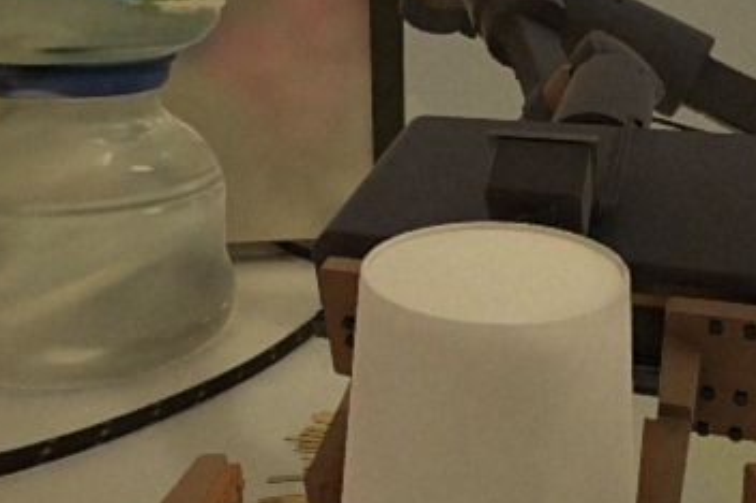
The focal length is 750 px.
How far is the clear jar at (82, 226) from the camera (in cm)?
60.9
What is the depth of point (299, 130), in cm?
88.6
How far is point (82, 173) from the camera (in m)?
0.60
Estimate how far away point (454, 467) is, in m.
0.12
